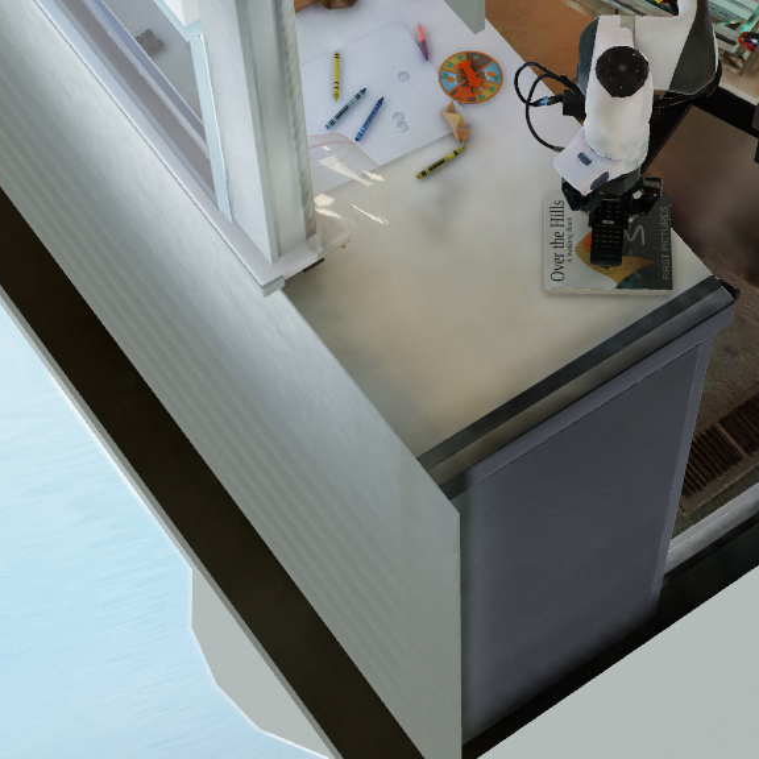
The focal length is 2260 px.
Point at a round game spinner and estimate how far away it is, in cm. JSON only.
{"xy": [467, 77], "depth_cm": 338.6}
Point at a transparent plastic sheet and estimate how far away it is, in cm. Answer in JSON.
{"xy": [365, 182], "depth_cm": 324.8}
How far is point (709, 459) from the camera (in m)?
4.297
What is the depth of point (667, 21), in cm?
297.8
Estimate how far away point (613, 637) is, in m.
4.078
